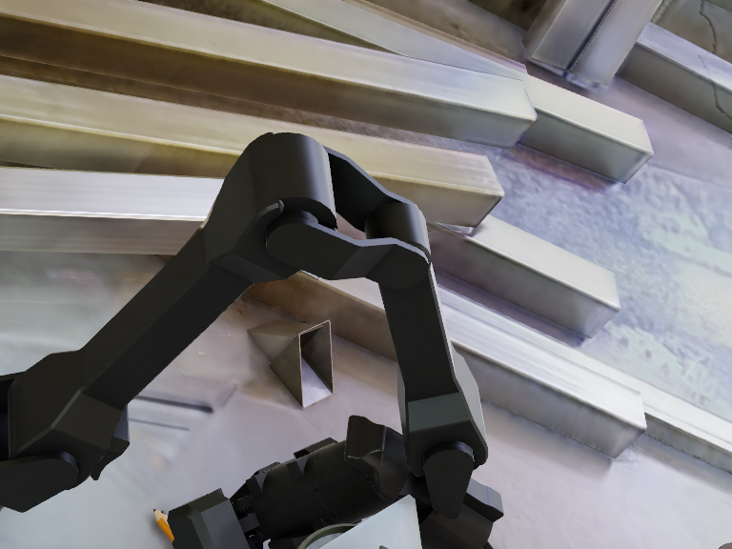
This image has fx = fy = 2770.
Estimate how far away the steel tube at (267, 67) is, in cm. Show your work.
Actual size: about 6.7 cm
Edge pixels: (261, 103), (274, 28)
Size in the image = sqrt((274 - 261)^2 + (103 - 28)^2) = 76 px
Depth = focal length * actual size / size in the image = 2770 * 6.7 / 76 = 244.2 cm
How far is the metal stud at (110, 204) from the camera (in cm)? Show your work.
Actual size: about 6.3 cm
Edge pixels: (108, 253), (112, 172)
Size in the image = sqrt((112 - 108)^2 + (253 - 172)^2) = 81 px
Depth = focal length * actual size / size in the image = 2770 * 6.3 / 81 = 215.4 cm
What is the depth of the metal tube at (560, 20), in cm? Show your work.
Actual size: about 6.1 cm
Edge pixels: (541, 8), (590, 39)
Size in the image = sqrt((590 - 541)^2 + (39 - 8)^2) = 58 px
Depth = focal length * actual size / size in the image = 2770 * 6.1 / 58 = 291.3 cm
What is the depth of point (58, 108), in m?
2.169
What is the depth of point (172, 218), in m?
2.166
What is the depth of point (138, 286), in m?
2.241
